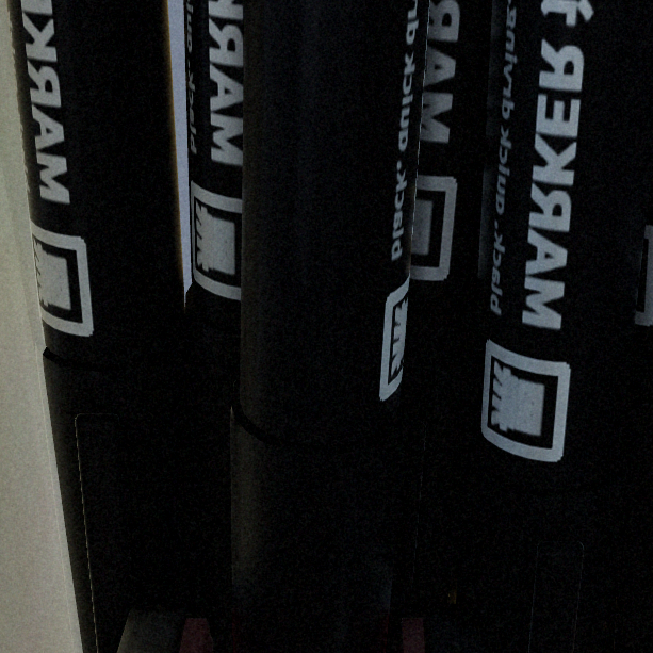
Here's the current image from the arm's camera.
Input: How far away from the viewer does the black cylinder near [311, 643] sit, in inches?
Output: roughly 4.0 inches
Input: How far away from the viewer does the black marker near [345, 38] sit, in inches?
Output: roughly 3.0 inches
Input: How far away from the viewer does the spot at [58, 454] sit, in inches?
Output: roughly 4.4 inches
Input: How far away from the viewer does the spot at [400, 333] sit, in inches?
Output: roughly 3.6 inches
